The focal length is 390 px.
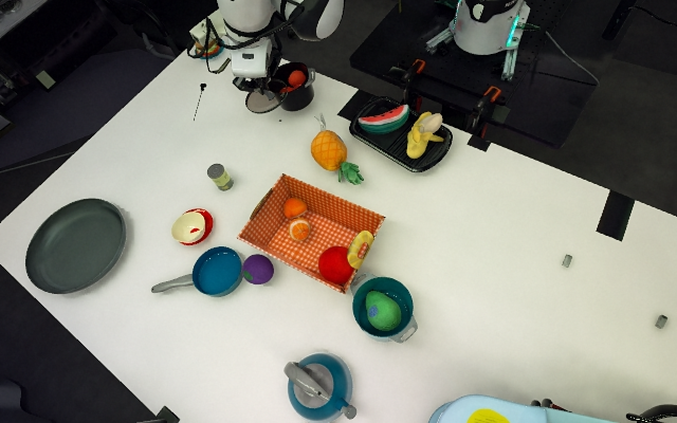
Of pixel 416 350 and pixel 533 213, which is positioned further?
pixel 533 213

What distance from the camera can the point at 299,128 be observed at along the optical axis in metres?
1.054

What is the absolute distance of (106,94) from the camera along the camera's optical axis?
2356mm

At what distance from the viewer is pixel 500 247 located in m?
0.828

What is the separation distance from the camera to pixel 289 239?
894mm

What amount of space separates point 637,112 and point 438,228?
63.18 inches

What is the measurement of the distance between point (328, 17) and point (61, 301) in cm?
86.7

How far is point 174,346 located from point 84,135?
1.923 m

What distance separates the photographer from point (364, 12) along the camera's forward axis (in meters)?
2.415

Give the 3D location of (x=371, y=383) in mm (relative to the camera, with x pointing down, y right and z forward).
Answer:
(328, 64, 740)

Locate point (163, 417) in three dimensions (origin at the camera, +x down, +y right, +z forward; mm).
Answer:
(402, -342, 757)

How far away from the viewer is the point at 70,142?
7.262ft

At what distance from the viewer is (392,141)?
0.992 meters

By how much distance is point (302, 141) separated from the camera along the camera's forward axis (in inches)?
40.67

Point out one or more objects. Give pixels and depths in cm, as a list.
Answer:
- cream bowl (179, 230): 93.1 cm
- watermelon plush toy (396, 120): 96.0 cm
- large dark grey pan (53, 259): 95.6 cm
- blue kettle (299, 376): 64.3 cm
- green plush toy (381, 308): 73.9 cm

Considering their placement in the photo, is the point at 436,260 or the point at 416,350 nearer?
the point at 416,350

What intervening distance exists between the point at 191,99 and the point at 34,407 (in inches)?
56.30

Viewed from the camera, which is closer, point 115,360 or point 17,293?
point 115,360
